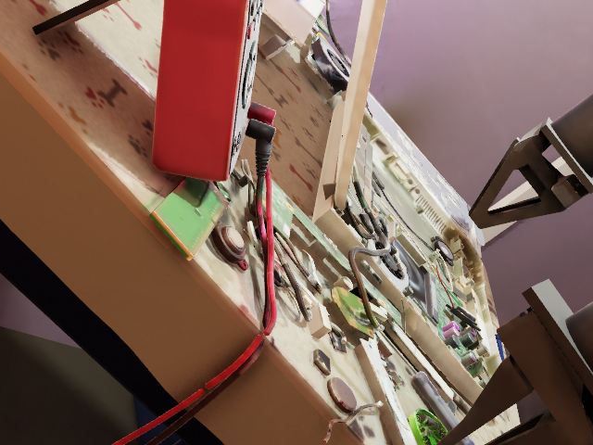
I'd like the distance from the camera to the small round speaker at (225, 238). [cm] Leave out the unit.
45
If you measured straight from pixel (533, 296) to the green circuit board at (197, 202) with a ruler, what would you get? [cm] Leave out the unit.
17
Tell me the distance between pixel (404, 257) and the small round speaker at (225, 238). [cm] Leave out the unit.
24
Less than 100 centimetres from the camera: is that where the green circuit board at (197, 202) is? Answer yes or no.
Yes.
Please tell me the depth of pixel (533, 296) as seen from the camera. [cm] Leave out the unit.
45
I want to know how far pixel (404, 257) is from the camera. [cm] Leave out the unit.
66
